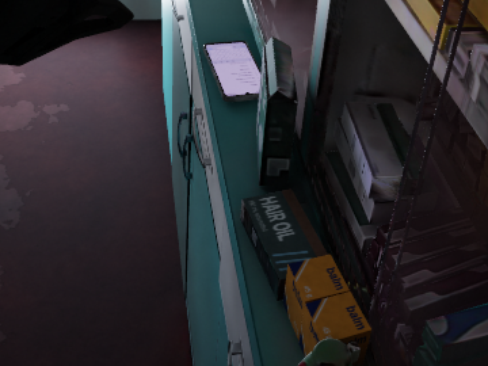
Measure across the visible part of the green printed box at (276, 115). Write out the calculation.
Physical size ≈ 19.4 cm
Endpoints: (270, 185), (283, 42)
Size in the image = √((283 - 270)² + (185 - 42)²) = 144 px
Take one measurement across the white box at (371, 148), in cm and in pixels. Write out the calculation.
Physical size ≈ 4.7 cm
Endpoints: (353, 155), (391, 142)
Size in the image = √((391 - 353)² + (155 - 142)²) = 40 px
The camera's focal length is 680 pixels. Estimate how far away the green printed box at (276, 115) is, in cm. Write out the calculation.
Depth = focal length · physical size / size in the image = 680 · 19.4 / 144 = 91.6 cm
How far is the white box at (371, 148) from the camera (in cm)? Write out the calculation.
Depth = focal length · physical size / size in the image = 680 · 4.7 / 40 = 79.9 cm
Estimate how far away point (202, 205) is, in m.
1.29
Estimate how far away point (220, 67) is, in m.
1.11
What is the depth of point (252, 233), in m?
0.80
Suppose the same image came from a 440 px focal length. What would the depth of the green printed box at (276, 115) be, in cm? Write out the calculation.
Depth = focal length · physical size / size in the image = 440 · 19.4 / 144 = 59.3 cm
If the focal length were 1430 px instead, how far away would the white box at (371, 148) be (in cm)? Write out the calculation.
Depth = focal length · physical size / size in the image = 1430 · 4.7 / 40 = 168.0 cm
